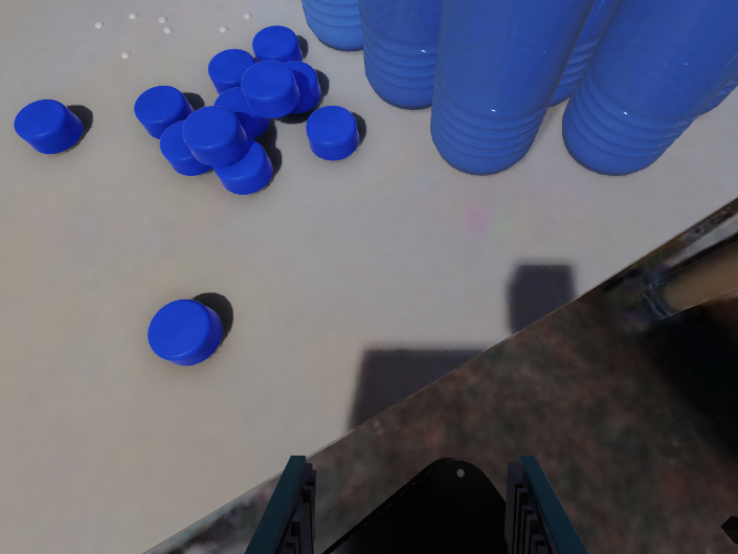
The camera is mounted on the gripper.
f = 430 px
How far should the end effector advance along its axis to be level with the blue cap at (46,137)?
[1] 28.8 cm
[2] 14.3 cm
2
Suppose you drive the end effector forward by 3.5 cm. Would you still come up short of the blue bottle cap at (188,338)?
[1] No
[2] Yes
2
How far ahead along the tool axis is the blue bottle at (509,40) from the TCP?
[1] 24.0 cm
[2] 6.5 cm
[3] 12.5 cm
2
What's the fingertip-to-target distance if the target is pixel (59,106)?
[1] 44.2 cm
[2] 27.6 cm
[3] 71.1 cm
2
Left or right: which way must the jaws travel to line up with the blue bottle at (509,40)?
[1] left
[2] right
2
For the fingers to point straight at the blue cap at (46,137), how much horizontal and vertical travel is needed?
[1] left: 19.8 cm and down: 10.3 cm
[2] right: 19.8 cm and up: 10.3 cm
[3] right: 19.8 cm and down: 10.3 cm
[4] left: 19.8 cm and up: 10.3 cm
4
In the gripper's frame of reference, is the blue bottle at (509,40) up or down from the jaws' axis, and how much?
[1] down: 13.2 cm
[2] up: 13.2 cm
2
